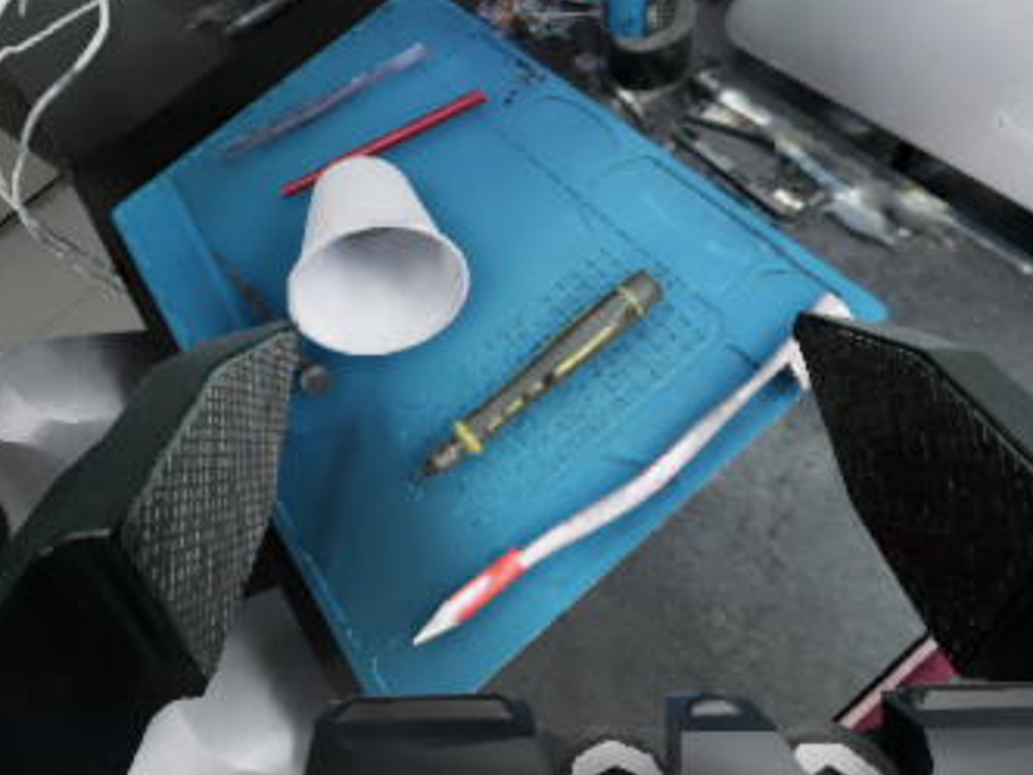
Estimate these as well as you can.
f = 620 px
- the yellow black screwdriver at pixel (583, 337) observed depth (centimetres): 23.5
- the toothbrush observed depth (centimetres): 21.2
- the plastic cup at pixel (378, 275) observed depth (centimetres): 28.7
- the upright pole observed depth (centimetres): 28.2
